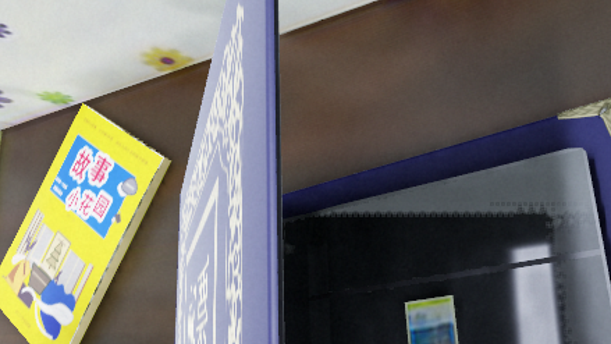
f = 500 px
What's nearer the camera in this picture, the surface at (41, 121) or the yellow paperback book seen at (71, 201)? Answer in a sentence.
The closer one is the yellow paperback book seen at (71, 201).
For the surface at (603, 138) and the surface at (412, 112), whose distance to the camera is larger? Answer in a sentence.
The more distant is the surface at (412, 112).
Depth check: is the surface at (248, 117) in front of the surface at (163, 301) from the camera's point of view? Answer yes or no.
yes
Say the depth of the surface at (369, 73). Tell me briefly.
Around 0.363 meters.
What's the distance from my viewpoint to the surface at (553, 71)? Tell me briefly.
Maybe 0.283 meters.
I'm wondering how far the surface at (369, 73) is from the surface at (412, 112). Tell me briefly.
About 0.050 meters apart.
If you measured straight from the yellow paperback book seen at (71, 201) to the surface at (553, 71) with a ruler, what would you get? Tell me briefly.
Looks like 0.423 meters.
